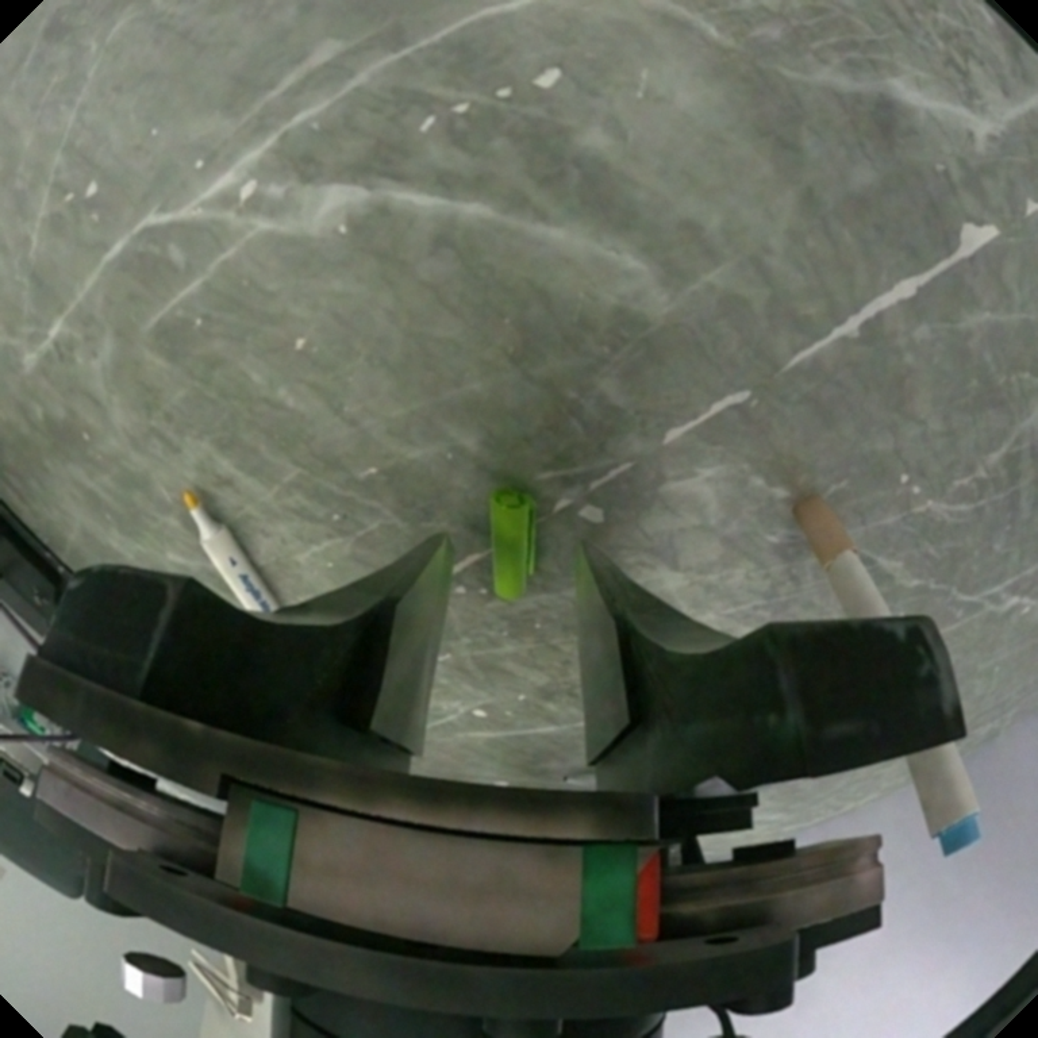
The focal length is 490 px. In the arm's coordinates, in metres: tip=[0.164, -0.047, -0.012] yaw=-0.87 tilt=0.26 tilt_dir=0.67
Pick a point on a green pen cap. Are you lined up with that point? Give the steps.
Green pen cap: pixel (512, 514)
Spot straight below the gripper: (515, 522)
Error right in the image ~ 0.000 m
Error up in the image ~ 0.003 m
Image right, in the arm's axes = (cos(yaw), sin(yaw)) = (cos(-0.87), sin(-0.87)) = (0.645, -0.764)
Image up, in the arm's axes = (-sin(yaw), cos(yaw)) = (0.764, 0.645)
Move = error right * image right + error up * image up = 0.000 * (0.645, -0.764) + 0.003 * (0.764, 0.645) = (0.002, 0.002) m
Goal = tip + move = (0.164, -0.047) + (0.002, 0.002) = (0.166, -0.045) m
Length of the move = sqrt(0.002**2 + 0.002**2) = 0.003 m
Lined up (within 0.02 m)? 0.003 < 0.02, so yes
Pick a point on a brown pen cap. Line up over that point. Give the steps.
Brown pen cap: pixel (815, 512)
Spot straight below the gripper: (515, 522)
Error right in the image ~ 0.101 m
Error up in the image ~ 0.008 m
Image right, in the arm's axes = (cos(yaw), sin(yaw)) = (cos(-0.87), sin(-0.87)) = (0.645, -0.764)
Image up, in the arm's axes = (-sin(yaw), cos(yaw)) = (0.764, 0.645)
Move = error right * image right + error up * image up = 0.101 * (0.645, -0.764) + 0.008 * (0.764, 0.645) = (0.071, -0.072) m
Goal = tip + move = (0.164, -0.047) + (0.071, -0.072) = (0.235, -0.119) m
Length of the move = sqrt(0.071**2 + (-0.072)**2) = 0.101 m
Lined up already (within 0.02 m)? 0.101 >= 0.02, so no
